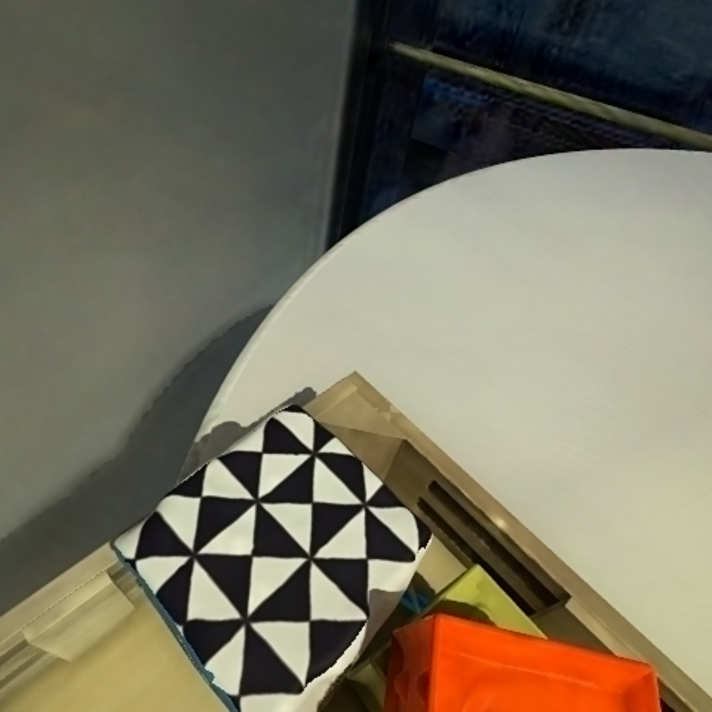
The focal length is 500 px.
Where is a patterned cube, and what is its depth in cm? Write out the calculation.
Position in the image: (248, 585)
Endpoints: (185, 654), (380, 479)
Size in pixels = √((380 - 185)² + (654 - 479)²) = 262 px
Real size ≈ 8.0 cm
Depth = focal length · real size / size in pixels = 500 · 8.0 / 262 = 15.3 cm
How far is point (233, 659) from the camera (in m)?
0.141
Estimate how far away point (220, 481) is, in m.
0.172
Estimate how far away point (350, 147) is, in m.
1.009
